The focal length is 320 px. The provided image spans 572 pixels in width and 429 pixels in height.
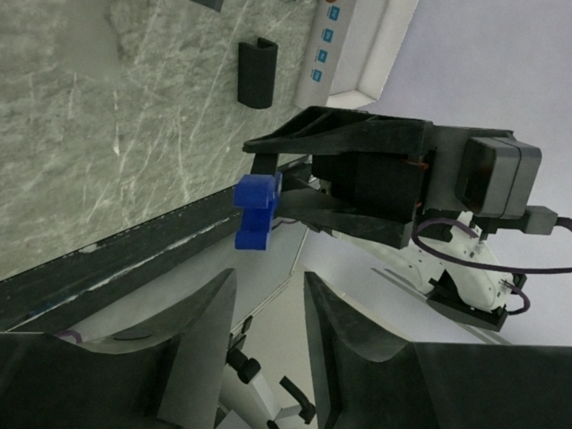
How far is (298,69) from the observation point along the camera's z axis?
525 mm

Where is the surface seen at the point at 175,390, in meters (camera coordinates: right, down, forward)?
(-0.025, 0.039, 0.071)

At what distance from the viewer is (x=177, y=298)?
1.915 feet

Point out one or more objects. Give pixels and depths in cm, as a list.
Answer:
- black curved shell (262,86): 41.3 cm

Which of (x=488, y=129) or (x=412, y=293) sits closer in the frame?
(x=488, y=129)

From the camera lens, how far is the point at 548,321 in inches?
30.08

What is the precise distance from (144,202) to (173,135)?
0.093m

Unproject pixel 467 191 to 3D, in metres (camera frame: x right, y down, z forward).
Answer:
(0.124, -0.016, 0.218)

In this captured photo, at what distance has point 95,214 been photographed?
13.84 inches

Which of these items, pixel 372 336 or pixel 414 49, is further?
pixel 414 49

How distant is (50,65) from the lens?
24.8cm

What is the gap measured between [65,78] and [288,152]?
0.653ft

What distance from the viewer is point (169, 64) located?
0.330m

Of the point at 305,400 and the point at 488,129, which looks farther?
the point at 305,400

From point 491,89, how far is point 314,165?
1.927 feet

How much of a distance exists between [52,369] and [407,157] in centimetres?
24.4

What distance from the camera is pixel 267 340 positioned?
1654 mm

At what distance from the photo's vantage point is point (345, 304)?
101 mm
